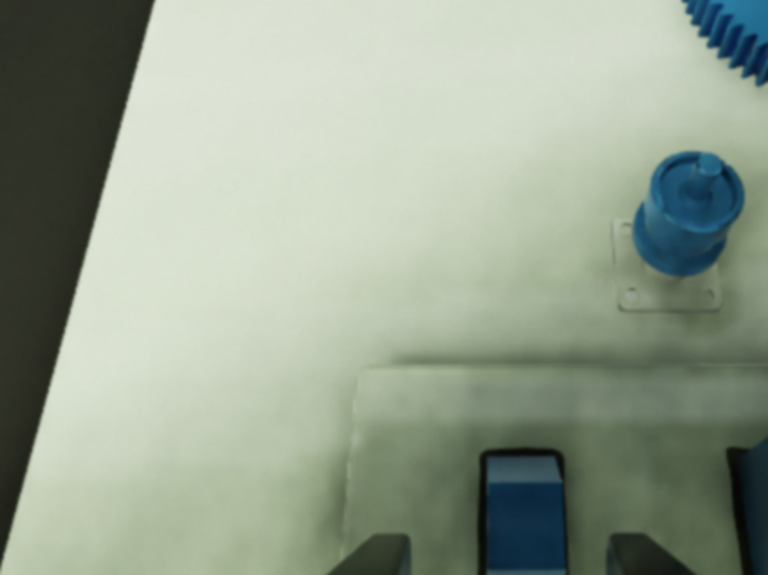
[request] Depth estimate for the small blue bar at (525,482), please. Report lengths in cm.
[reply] Somewhere near 9.7 cm.
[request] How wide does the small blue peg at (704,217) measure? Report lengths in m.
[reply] About 0.013 m, judging by the image.
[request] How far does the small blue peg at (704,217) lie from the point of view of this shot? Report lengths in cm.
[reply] About 11.4 cm.
